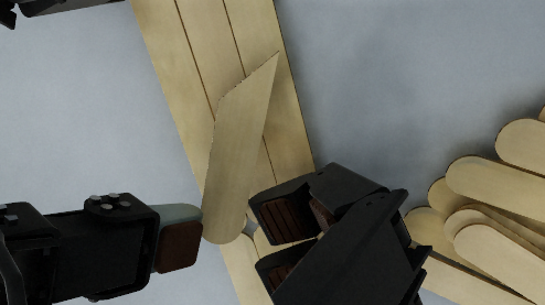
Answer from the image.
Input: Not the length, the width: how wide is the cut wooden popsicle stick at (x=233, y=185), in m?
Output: 0.018 meters.
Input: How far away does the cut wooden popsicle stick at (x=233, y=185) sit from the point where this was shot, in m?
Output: 0.200 meters.
